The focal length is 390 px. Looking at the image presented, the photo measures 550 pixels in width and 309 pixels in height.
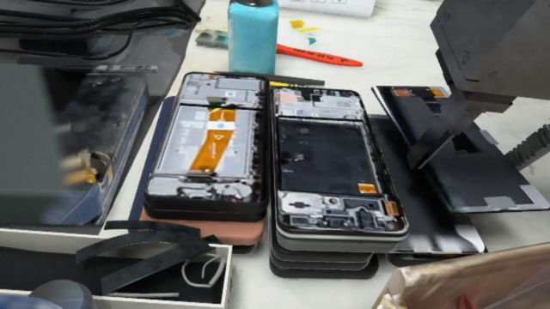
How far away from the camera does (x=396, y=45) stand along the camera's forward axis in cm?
53.0

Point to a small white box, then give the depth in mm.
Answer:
(162, 249), 213 mm

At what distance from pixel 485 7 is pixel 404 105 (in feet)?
0.532

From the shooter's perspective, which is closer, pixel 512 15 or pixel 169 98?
pixel 512 15

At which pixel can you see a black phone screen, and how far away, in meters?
[471, 164], 0.259 meters

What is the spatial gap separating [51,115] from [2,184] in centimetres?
7.5

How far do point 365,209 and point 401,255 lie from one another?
46mm

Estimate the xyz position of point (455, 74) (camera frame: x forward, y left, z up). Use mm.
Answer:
(167, -77, 34)

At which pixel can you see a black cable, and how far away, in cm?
(83, 24), 46.5 cm

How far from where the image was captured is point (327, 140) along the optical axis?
0.925 ft

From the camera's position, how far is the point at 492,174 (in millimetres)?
253

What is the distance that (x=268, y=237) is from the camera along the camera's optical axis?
0.837 feet

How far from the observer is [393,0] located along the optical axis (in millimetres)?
681

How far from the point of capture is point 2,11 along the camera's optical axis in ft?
1.608

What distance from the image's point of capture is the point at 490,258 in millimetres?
141

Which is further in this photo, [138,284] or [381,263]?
[381,263]

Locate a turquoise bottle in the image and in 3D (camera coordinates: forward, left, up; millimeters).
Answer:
(254,33), at (392, 20, 121)

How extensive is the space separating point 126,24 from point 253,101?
305 mm

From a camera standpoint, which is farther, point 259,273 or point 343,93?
point 343,93

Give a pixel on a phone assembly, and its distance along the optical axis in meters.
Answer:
[214, 130], 0.279 meters

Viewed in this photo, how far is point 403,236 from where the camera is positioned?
216 mm

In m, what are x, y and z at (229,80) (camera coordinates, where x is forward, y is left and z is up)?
(0.330, 0.038, 0.062)
